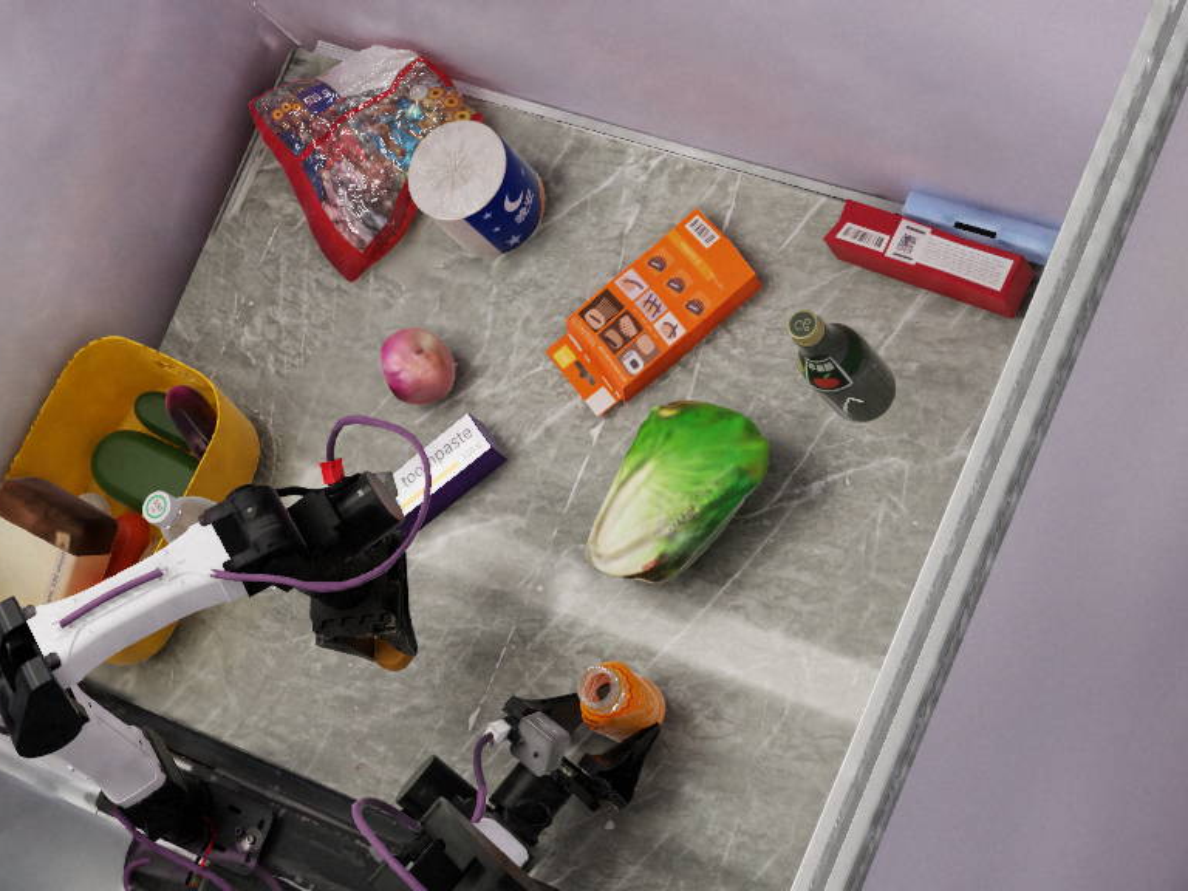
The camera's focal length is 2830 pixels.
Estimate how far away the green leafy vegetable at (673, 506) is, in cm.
261.0
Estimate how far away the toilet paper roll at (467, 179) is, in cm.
288.9
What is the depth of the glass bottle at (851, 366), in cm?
255.5
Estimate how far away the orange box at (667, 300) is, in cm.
273.7
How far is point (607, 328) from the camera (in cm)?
275.0
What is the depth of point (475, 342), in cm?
284.0
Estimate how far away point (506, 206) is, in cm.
278.8
